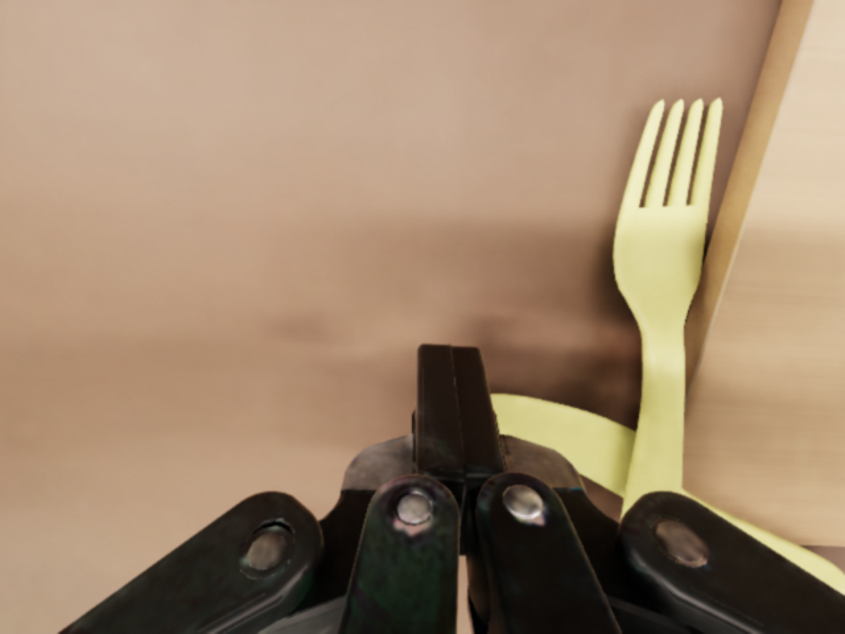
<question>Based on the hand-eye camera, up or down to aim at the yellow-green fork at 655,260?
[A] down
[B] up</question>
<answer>[B]</answer>
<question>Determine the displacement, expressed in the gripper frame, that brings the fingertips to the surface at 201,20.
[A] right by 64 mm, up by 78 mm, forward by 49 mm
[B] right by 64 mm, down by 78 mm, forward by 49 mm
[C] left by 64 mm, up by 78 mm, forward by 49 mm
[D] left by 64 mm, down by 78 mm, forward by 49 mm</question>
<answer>[C]</answer>
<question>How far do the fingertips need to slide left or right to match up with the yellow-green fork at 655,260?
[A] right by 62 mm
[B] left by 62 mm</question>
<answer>[A]</answer>
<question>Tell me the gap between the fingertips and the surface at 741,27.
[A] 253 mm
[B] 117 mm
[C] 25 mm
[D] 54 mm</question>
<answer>[B]</answer>
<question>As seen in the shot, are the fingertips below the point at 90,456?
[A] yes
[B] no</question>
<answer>[B]</answer>
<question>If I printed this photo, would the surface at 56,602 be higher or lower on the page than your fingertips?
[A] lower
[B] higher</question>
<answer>[A]</answer>
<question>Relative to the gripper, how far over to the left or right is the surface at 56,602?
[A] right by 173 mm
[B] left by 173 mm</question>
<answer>[B]</answer>
